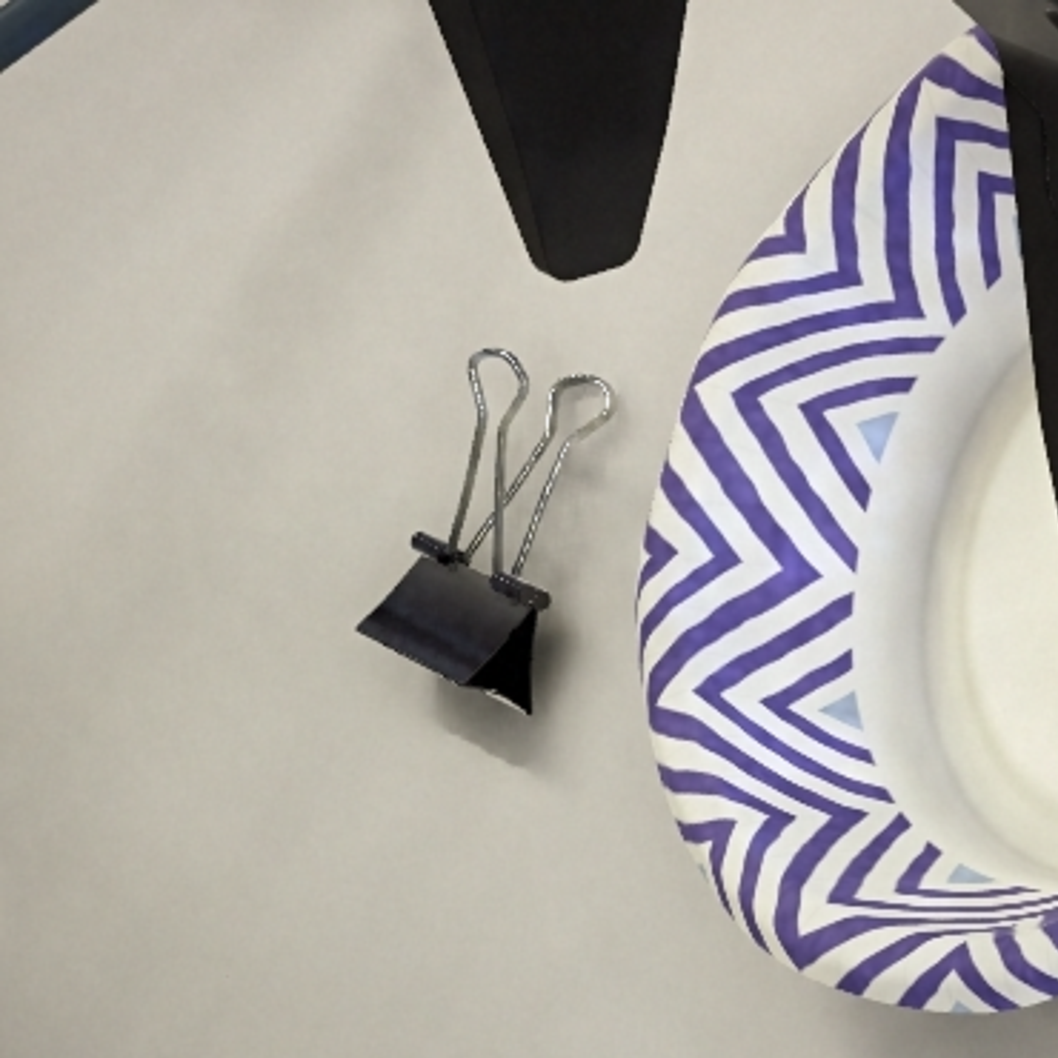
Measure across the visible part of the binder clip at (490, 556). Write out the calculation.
Physical span: about 5.6 cm
Edges: (440, 677), (565, 377)
Span in the image = sqrt((565 - 440)^2 + (677 - 377)^2) = 325 px
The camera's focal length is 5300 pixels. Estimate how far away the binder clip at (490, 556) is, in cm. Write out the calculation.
Distance = focal length * physical span / span in the image = 5300 * 5.6 / 325 = 91.3 cm
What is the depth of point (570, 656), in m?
0.863
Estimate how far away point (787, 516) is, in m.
0.797
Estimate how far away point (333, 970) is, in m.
0.885
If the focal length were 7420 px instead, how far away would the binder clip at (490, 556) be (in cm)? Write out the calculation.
Distance = focal length * physical span / span in the image = 7420 * 5.6 / 325 = 127.9 cm
